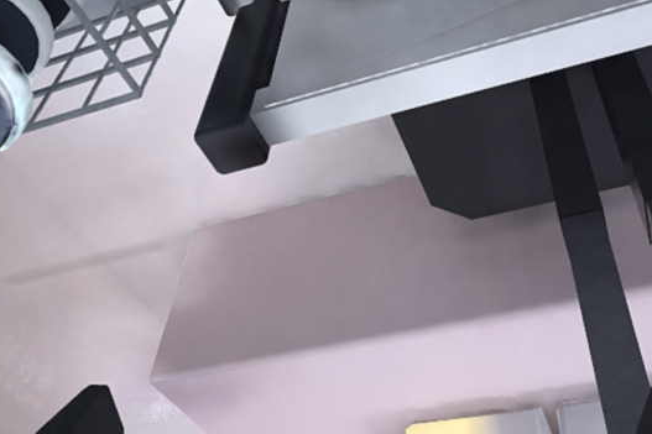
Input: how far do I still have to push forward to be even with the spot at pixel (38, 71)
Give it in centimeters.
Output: 30.5 centimeters from the fingertips.
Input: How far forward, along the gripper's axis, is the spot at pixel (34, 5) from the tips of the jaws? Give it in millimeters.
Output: Approximately 302 millimeters.
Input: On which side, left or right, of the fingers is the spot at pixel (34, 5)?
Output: Left, that's it.
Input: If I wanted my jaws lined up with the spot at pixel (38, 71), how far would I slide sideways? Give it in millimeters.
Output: Roughly 208 millimeters left.
